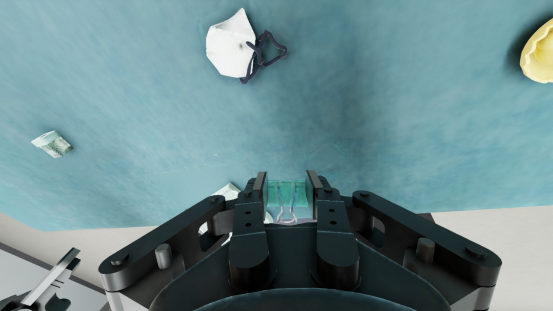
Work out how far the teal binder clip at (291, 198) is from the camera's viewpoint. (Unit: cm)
15.9 centimeters.

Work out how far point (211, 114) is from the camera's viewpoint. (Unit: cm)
22.5 centimeters.

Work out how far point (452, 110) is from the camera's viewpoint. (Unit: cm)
18.2 centimeters.

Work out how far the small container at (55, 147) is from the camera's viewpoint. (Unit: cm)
28.2 centimeters.

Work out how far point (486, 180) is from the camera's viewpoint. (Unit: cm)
22.4 centimeters.

